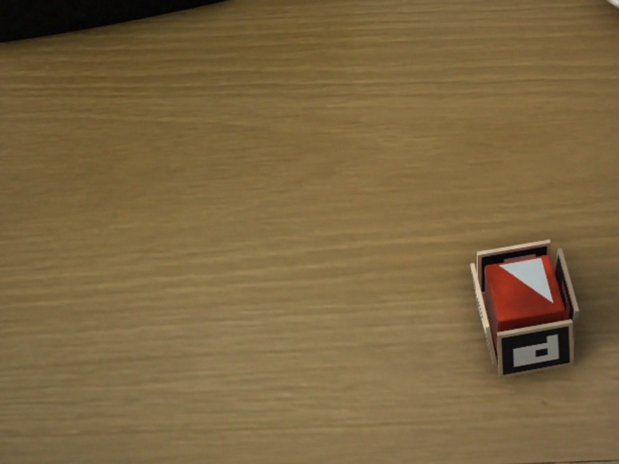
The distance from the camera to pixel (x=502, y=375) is 57 cm.
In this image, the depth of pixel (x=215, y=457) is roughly 56 cm.
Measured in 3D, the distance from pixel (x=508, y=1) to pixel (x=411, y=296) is 15 cm.
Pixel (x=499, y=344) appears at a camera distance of 55 cm.
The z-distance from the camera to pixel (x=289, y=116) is 65 cm.
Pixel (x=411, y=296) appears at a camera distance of 59 cm.
